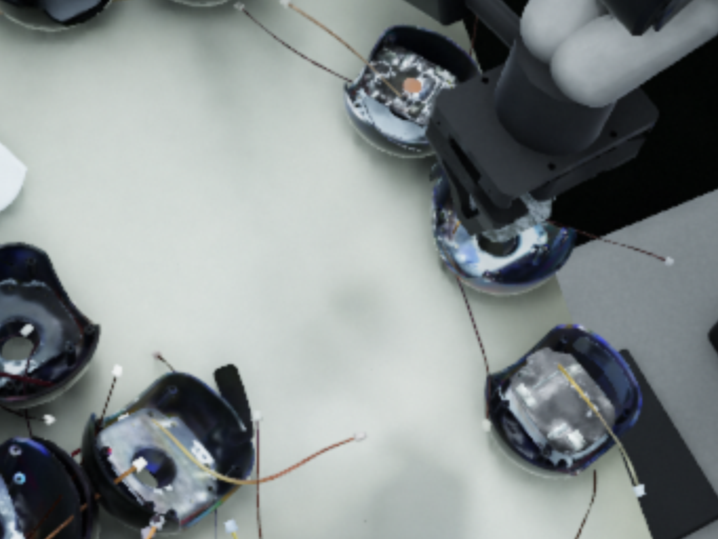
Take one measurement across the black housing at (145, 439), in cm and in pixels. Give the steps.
Actual size ≈ 8.8 cm
Edges: (84, 428), (254, 461)
Size in pixels = √((254 − 84)² + (461 − 428)²) = 173 px
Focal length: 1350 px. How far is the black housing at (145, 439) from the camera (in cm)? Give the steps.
Depth = focal length × actual size / size in pixels = 1350 × 8.8 / 173 = 68.7 cm
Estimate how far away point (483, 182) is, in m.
0.658
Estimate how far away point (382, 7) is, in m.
0.876
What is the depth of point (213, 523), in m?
0.692
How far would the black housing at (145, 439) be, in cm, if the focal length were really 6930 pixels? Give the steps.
Depth = focal length × actual size / size in pixels = 6930 × 8.8 / 173 = 352.5 cm
